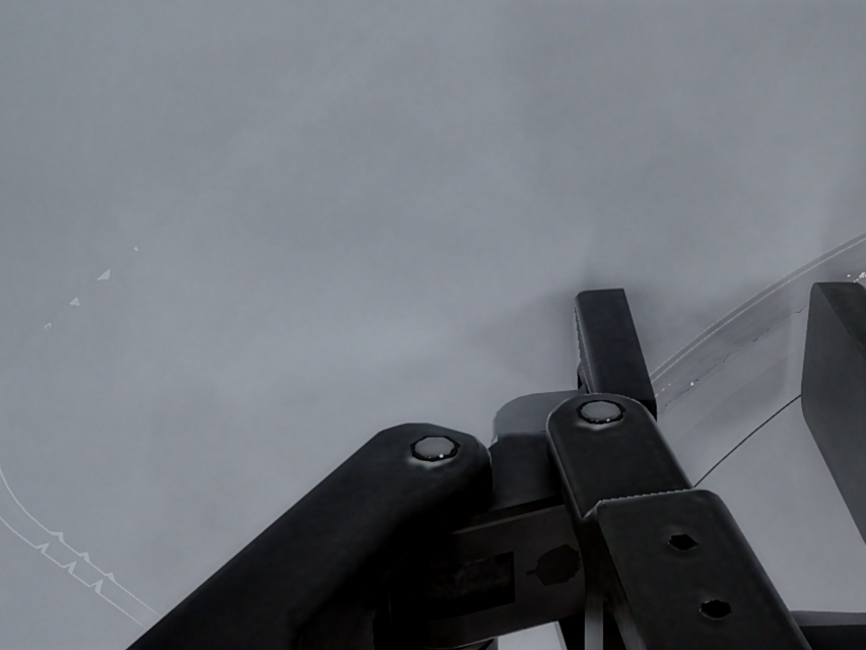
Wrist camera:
Input: From the hand camera, give point (690, 221)'s vertical offset from the gripper centerline. Answer in a sentence.
Output: In the eye-in-hand camera, the up/down gap between the gripper's aim and point (690, 221) is 0.7 inches up.
Input: How far laterally do the gripper fingers have to travel to be aligned with point (785, 175)? Answer in a sentence.
Output: The TCP must translate sideways to align with point (785, 175), by 0.4 inches right.
Input: how far ahead of the gripper tips is point (690, 221) along its axis
Answer in a sentence.
Output: Point (690, 221) lies ahead of the gripper tips, along the gripper axis, by 0.2 inches.
